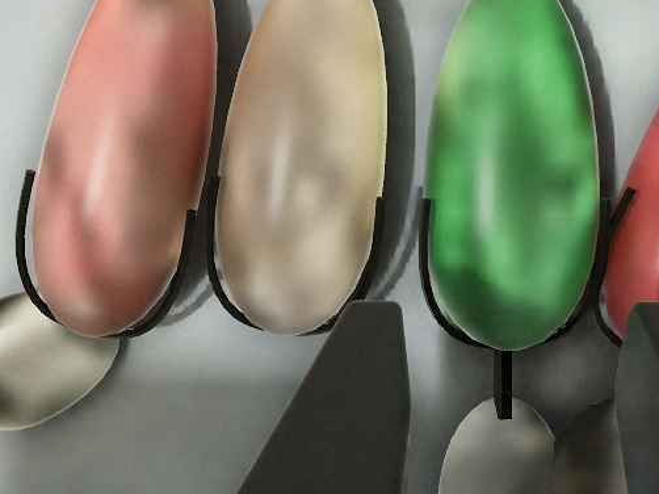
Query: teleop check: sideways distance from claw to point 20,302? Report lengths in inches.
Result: left: 1.7 in
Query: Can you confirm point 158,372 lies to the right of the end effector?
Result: no
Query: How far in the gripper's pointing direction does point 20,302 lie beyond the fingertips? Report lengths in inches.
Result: approximately 0.6 in
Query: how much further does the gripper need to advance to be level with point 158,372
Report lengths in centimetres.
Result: approximately 1.5 cm
